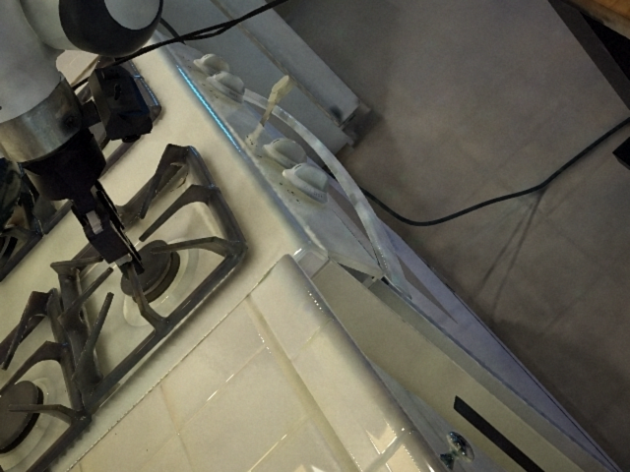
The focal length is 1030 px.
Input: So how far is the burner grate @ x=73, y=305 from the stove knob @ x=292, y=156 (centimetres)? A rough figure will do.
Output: The segment joining the burner grate @ x=73, y=305 and the stove knob @ x=292, y=156 has a length of 30 cm.
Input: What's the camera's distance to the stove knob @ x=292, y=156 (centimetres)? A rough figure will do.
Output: Seen from the camera, the stove knob @ x=292, y=156 lies at a depth of 119 cm.
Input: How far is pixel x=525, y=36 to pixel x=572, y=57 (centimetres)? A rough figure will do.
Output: Pixel x=525, y=36 and pixel x=572, y=57 sit about 20 cm from each other.
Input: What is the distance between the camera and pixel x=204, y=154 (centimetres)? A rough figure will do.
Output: From where the picture was taken, pixel x=204, y=154 is about 119 cm away.
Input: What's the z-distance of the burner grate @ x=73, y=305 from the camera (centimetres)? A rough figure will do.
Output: The photo places the burner grate @ x=73, y=305 at a depth of 110 cm.
